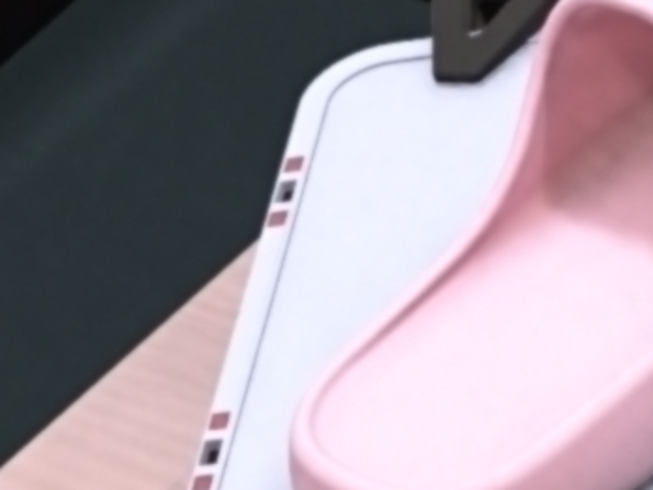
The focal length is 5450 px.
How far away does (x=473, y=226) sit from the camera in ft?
4.640

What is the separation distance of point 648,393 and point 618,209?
3.27 inches

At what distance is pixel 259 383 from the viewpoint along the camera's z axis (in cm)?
144.6

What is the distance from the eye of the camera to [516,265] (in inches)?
55.62

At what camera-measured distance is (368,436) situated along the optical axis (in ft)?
4.505

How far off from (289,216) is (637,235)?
5.02 inches

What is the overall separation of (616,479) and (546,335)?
0.166 feet

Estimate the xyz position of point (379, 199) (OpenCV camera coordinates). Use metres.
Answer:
(0.015, -0.012, 1.496)

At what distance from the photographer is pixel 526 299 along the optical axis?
4.594ft

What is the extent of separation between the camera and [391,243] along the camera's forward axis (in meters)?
1.479

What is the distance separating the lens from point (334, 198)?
4.931 ft

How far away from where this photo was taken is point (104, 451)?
173.5cm

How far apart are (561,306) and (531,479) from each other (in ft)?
0.222

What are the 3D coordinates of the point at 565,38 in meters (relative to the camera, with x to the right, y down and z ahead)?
(0.062, -0.054, 1.417)

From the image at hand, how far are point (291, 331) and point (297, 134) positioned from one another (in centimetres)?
8.9

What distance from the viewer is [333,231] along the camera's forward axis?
149.1 cm

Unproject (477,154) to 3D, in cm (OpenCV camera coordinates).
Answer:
(4.2, -2.5, 150.0)
